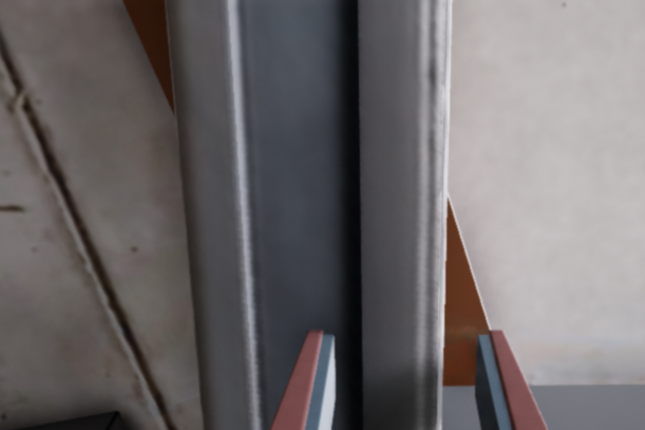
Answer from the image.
* **the surface at (x=290, y=11) horizontal side vs hand:** left
* **the surface at (x=344, y=217) horizontal side vs hand:** left
* **the surface at (x=301, y=155) horizontal side vs hand:** left
* **tool tip to the surface at (x=301, y=155) along axis (millimeters):** 9
